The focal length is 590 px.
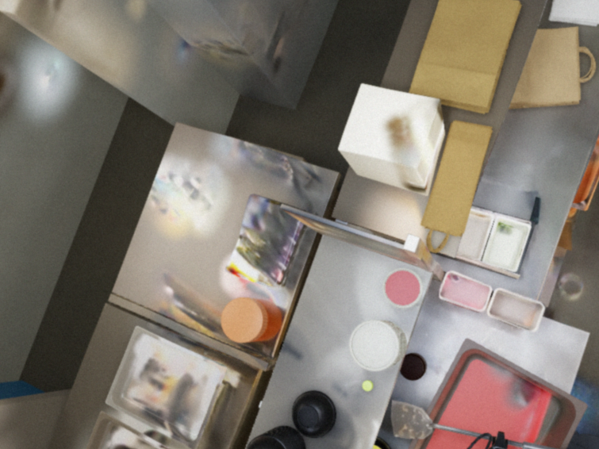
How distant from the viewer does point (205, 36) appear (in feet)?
8.053

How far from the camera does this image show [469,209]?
57.99 inches

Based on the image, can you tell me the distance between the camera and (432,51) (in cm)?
153.8

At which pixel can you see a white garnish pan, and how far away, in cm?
[501,250], 187.0 cm

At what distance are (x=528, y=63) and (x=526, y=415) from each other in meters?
1.120

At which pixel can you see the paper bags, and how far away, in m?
(454, 197), 1.484 m

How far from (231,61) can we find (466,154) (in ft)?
4.918

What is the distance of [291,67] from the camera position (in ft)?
9.493

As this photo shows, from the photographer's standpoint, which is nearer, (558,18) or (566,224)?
(558,18)

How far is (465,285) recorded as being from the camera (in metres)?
1.781

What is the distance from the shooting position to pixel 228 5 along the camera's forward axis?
2230 millimetres

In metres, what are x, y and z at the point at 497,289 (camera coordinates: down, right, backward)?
(0.185, 0.566, -1.677)

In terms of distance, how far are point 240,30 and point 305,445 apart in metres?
1.619

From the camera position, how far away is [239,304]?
1.880m

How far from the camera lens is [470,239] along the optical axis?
1.903m

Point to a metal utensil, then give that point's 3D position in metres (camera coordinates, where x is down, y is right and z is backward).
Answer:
(406,420), at (0.592, 0.323, -1.768)

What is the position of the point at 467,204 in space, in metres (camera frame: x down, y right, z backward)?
(-0.051, 0.422, -1.473)

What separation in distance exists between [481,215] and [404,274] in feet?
1.755

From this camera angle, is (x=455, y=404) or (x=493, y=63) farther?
(x=455, y=404)

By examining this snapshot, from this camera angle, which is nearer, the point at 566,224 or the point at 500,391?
the point at 500,391
